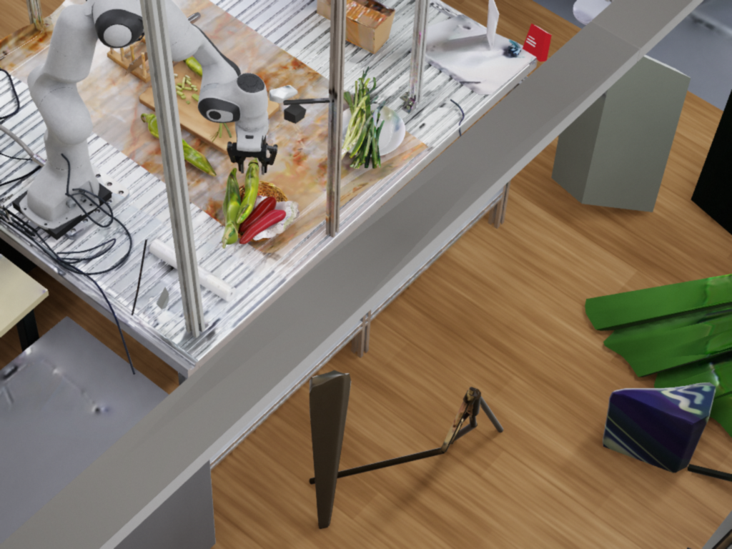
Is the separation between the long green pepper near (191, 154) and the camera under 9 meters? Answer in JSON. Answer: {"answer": true}
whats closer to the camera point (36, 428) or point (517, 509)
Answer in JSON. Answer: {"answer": "point (36, 428)"}
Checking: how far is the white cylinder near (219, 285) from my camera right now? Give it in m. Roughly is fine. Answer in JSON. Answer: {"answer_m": 4.3}
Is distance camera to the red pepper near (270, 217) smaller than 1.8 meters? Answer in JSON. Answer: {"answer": false}
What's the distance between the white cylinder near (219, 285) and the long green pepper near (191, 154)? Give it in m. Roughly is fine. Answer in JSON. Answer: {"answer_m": 0.5}
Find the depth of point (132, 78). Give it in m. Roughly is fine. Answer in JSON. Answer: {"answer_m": 4.8}
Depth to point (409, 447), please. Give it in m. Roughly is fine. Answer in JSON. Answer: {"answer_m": 4.9}
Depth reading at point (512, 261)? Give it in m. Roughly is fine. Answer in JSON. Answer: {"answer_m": 5.4}
